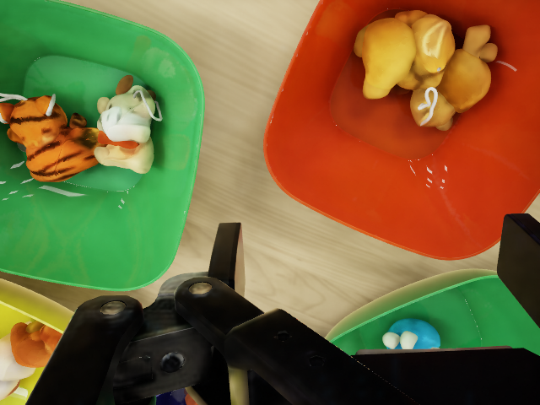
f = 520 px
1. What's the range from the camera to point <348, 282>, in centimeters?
About 48.3 cm
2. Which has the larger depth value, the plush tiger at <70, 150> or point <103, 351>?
The plush tiger at <70, 150>
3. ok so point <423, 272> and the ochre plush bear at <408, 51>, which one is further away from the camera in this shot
Point <423, 272>
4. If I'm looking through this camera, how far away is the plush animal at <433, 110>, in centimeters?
About 37.5 cm
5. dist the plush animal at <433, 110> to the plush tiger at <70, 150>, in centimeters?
About 27.3 cm
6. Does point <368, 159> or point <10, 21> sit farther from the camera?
Point <368, 159>
